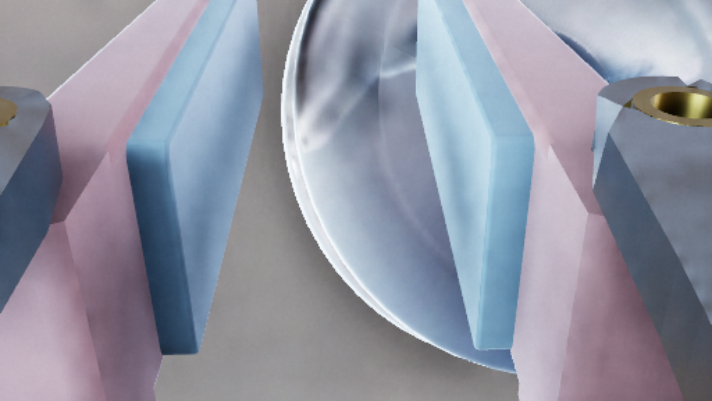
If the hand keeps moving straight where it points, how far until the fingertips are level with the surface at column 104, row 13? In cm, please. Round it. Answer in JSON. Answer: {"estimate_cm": 2}
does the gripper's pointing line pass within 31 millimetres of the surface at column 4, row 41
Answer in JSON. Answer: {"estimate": false}
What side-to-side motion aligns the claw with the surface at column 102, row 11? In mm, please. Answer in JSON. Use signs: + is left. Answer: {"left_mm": 39}
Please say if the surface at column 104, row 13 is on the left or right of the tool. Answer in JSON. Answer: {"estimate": "left"}
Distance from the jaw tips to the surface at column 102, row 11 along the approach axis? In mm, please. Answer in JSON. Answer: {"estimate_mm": 20}
